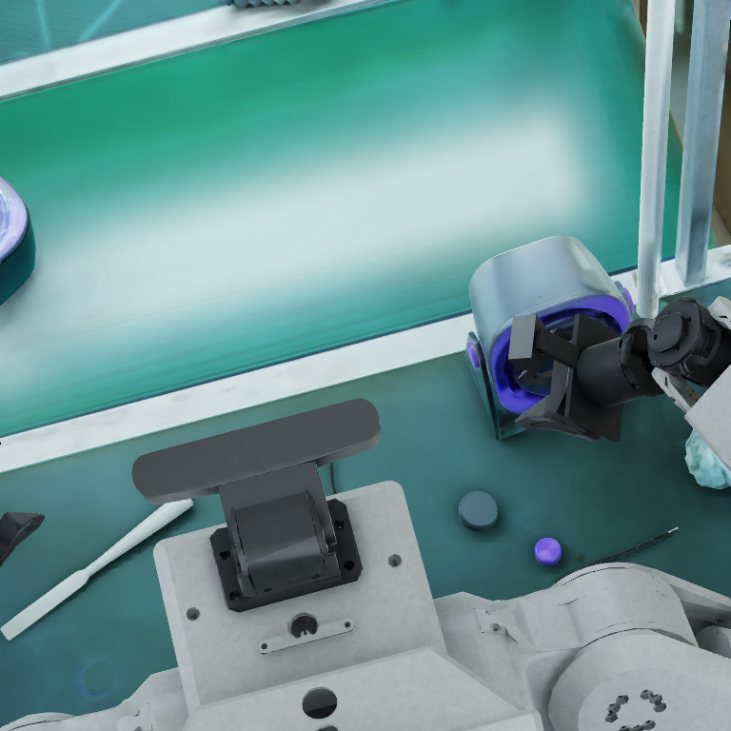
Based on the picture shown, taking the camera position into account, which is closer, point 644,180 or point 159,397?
point 644,180

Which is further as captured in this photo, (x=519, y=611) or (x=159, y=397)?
(x=159, y=397)

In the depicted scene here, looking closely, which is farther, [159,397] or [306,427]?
[159,397]

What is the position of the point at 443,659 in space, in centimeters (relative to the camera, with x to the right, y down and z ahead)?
(5.2, 19.5, 171.8)

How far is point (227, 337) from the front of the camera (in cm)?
272.1

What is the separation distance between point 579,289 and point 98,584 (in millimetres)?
571

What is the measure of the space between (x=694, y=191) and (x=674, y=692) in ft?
2.509

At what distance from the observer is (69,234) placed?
2790mm

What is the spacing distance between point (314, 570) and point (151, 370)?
0.953 meters

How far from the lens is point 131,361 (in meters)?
2.719

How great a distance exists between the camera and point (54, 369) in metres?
2.723

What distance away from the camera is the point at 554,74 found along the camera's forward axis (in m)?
2.820

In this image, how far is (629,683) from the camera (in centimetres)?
184.8

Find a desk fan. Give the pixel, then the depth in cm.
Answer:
(499, 292), 250.9 cm

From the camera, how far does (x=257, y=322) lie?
2.726 m

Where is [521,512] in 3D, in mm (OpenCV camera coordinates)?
(156, 148, 2598)

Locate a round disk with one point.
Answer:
(480,519)

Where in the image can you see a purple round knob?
(543, 552)

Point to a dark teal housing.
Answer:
(9, 276)

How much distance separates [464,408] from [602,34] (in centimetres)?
47.7

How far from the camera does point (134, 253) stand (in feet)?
9.098
